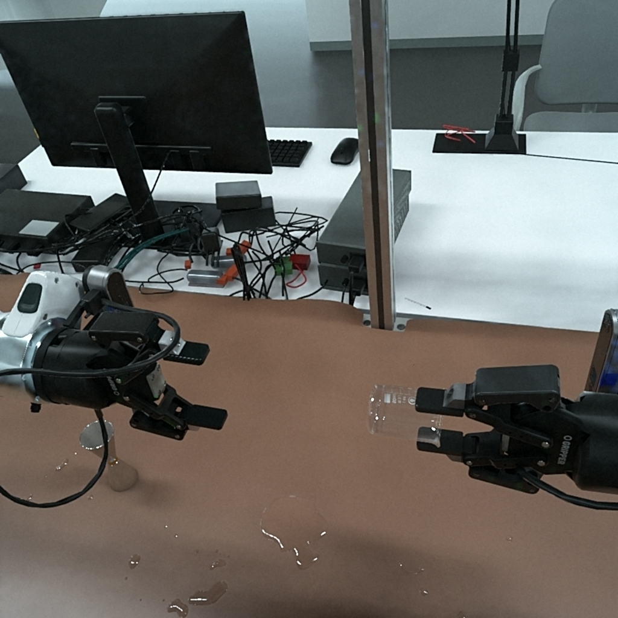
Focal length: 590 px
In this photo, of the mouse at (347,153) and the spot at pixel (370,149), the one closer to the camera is the spot at pixel (370,149).
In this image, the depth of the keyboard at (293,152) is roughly one hundred fifty-seven centimetres.
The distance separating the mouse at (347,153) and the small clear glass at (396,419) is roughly one hundred fifteen centimetres.
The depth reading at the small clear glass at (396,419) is forty-eight centimetres.
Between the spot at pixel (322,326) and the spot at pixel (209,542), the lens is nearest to the spot at pixel (209,542).
